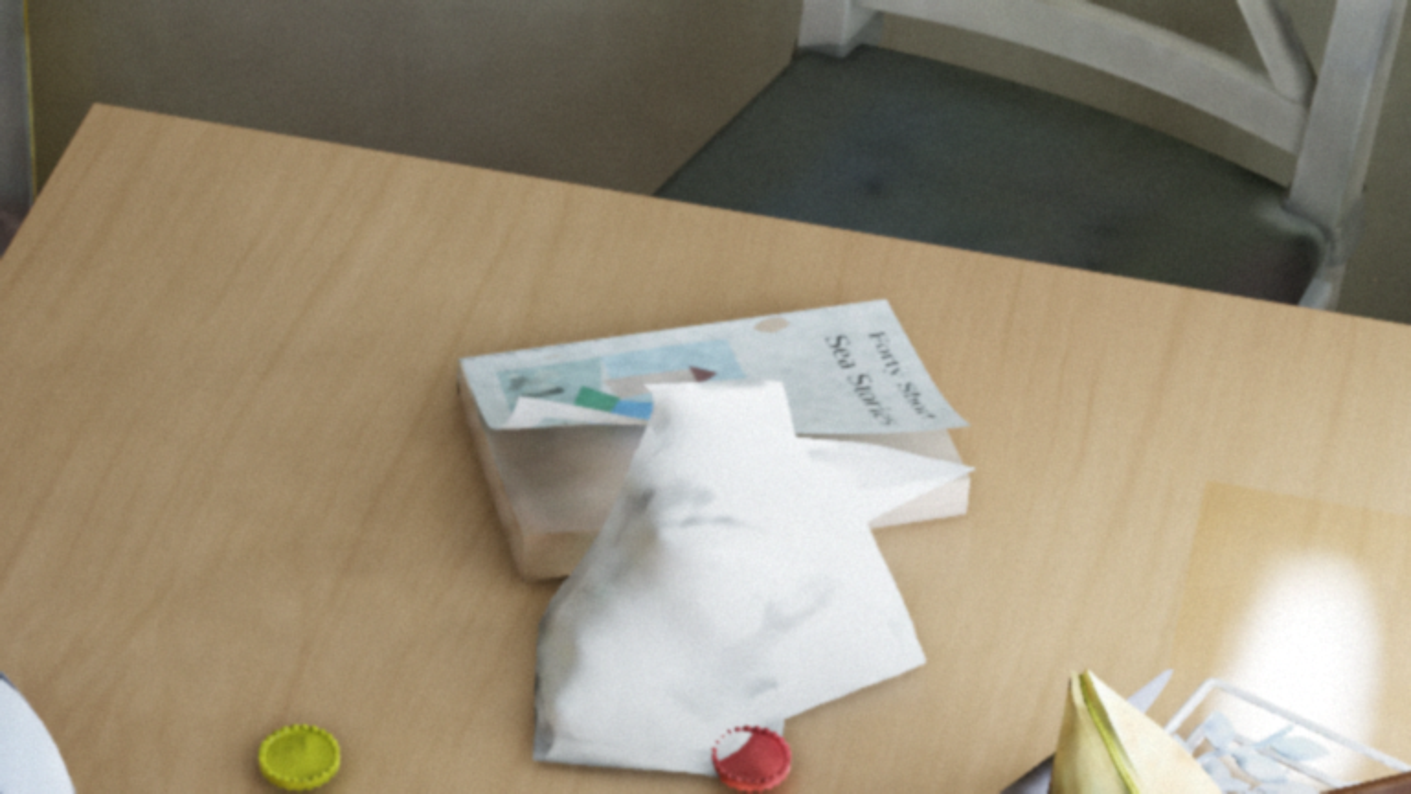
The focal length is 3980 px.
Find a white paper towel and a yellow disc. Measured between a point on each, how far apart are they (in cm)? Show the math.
White paper towel: at (811, 607), depth ≈ 164.3 cm
Yellow disc: at (316, 763), depth ≈ 159.3 cm
Difference in the image plane ≈ 20.8 cm
Depth difference = 164.3 - 159.3 = 5.0 cm
Straight-line distance = sqrt(difference in the image plane^2 + depth difference^2) = sqrt(20.8^2 + 5.0^2) = 21.4 cm
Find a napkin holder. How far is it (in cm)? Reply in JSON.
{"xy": [1270, 780], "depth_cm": 156.3}
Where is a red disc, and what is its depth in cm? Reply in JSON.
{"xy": [752, 769], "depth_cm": 160.0}
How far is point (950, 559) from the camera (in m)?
1.707
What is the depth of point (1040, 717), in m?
1.635
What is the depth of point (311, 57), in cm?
276.9
